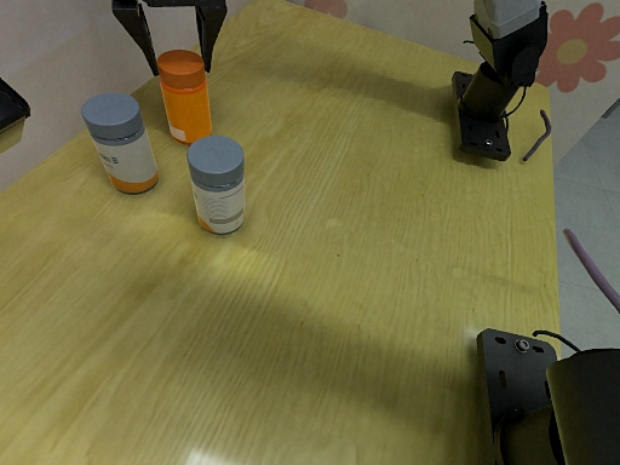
What's the camera's distance to the grey jar lid seen at 214,159 in centimeters?
Around 32.0 centimetres
How far is the orange vitamin bottle seen at 190,113 from where the picture was taken in centimeters?
Around 42.1 centimetres
Quick one: depth of the vitamin jar lid seen at 119,118 in centimeters?
Around 33.2 centimetres
